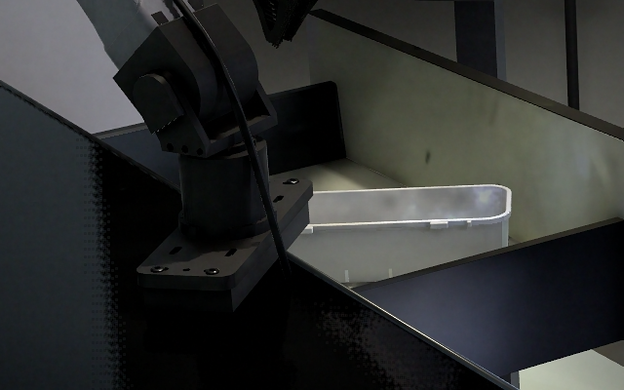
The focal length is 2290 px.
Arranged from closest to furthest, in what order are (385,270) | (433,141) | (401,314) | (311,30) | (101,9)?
(101,9)
(401,314)
(385,270)
(433,141)
(311,30)

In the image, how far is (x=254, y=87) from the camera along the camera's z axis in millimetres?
1602

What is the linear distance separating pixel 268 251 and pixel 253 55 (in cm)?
13.7

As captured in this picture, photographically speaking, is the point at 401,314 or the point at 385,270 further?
the point at 385,270

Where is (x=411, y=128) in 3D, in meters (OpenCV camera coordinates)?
(0.100, -0.067, 2.296)

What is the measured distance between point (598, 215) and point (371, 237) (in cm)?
20.4

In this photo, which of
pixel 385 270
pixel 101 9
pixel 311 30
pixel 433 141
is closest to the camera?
pixel 101 9

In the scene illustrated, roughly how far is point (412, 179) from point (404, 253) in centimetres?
26.2

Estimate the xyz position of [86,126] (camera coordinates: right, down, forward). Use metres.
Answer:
(-0.313, -0.095, 3.166)

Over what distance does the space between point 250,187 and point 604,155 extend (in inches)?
20.27

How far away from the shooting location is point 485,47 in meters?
2.340

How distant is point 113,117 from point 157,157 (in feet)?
2.802

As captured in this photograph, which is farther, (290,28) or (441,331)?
(290,28)

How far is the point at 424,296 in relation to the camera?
190.7cm

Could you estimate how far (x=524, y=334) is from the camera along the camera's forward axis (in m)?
1.970

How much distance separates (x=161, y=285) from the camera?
152.9 centimetres

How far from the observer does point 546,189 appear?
82.43 inches

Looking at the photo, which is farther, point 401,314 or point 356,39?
point 356,39

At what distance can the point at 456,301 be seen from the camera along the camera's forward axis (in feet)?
6.315

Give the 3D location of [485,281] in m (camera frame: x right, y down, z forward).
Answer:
(0.146, 0.073, 1.933)

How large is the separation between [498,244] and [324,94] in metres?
0.418

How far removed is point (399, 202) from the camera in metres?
2.143

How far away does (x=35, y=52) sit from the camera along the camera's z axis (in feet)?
10.172
